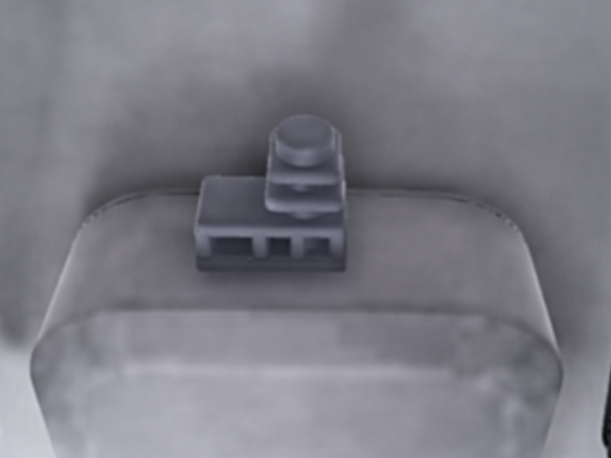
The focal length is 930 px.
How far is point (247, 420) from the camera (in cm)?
12.1
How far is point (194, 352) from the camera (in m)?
0.11
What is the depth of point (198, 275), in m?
0.12
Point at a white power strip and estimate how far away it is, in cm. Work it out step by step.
Location: (217, 401)
Edges: (36, 397), (558, 397)
Size in the image = 558 - 36 = 522 px
Real size ~ 6.8 cm
Distance from the camera = focal length * real size / size in the image = 930 * 6.8 / 522 = 12.1 cm
